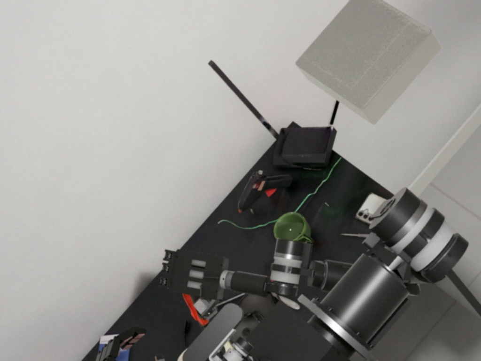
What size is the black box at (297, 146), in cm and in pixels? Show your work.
Physical size ≈ 17.5 cm
Edge pixels: (275, 147), (332, 146)
Apparent size = √((332 − 275)² + (147 − 146)²) = 57 px
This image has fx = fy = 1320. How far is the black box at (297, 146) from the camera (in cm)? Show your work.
Distance from the camera = focal length × physical size / apparent size = 1320 × 17.5 / 57 = 405.3 cm
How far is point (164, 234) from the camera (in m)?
3.848
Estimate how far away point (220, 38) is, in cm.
358.3
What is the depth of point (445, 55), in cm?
427.9
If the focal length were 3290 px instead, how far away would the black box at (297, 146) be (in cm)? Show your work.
Distance from the camera = focal length × physical size / apparent size = 3290 × 17.5 / 57 = 1010.1 cm
